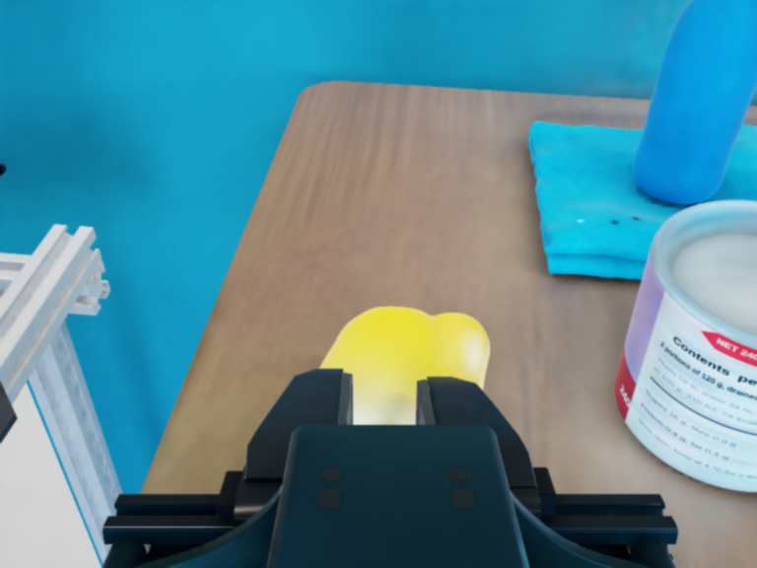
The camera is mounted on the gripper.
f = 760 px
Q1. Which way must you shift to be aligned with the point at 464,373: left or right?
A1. The point at 464,373? right.

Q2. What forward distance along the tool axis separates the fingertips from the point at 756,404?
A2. The point at 756,404 is 0.012 meters ahead.

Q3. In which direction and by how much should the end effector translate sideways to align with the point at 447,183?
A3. Estimate: 0.029 meters right.

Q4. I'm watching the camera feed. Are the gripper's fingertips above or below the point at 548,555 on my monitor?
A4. The gripper's fingertips appear above the point at 548,555 in the picture.

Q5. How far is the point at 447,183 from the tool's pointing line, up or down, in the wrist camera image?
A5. Just 0.009 meters up.

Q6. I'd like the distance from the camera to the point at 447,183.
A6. Somewhere near 0.336 meters.

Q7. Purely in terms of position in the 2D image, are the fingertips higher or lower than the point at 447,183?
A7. In the 2D image, the fingertips appear lower than the point at 447,183.

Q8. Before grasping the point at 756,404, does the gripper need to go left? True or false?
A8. False.

